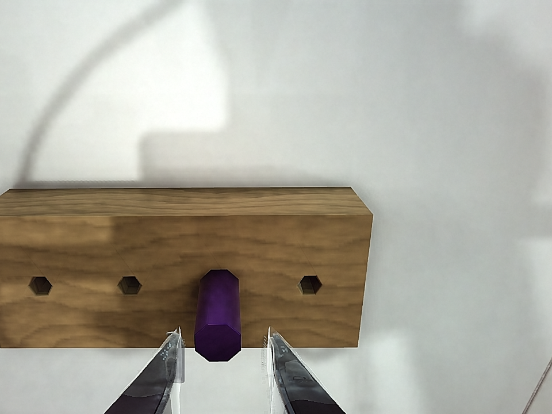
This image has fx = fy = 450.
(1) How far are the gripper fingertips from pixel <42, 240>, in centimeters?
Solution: approximately 6.0 centimeters
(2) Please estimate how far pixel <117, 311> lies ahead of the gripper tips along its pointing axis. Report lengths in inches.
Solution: approximately 1.0 inches
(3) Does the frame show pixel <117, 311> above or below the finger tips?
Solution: above
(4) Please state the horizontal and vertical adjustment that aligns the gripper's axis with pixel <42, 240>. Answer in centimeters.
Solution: left 5.0 centimeters / up 2.1 centimeters
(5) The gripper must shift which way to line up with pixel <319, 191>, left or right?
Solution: right
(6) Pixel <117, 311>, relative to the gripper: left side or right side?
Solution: left
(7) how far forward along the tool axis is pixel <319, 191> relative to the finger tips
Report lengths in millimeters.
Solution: approximately 43 millimeters
